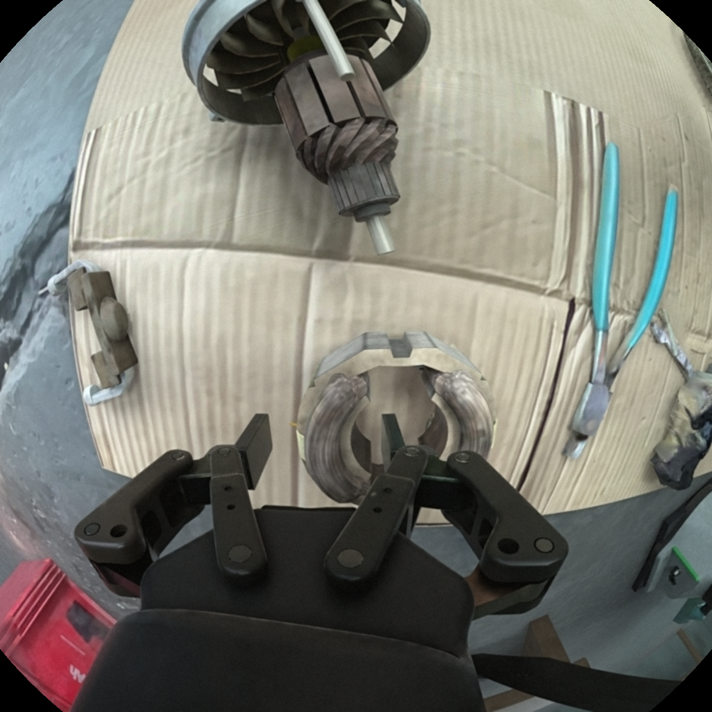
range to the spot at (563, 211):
16.0 cm
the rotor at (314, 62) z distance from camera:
7.7 cm
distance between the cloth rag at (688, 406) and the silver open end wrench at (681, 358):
4.5 cm
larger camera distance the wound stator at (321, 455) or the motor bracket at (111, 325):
The motor bracket
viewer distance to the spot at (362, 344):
14.4 cm
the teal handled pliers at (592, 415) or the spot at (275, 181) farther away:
The teal handled pliers at (592, 415)
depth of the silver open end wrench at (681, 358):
18.3 cm
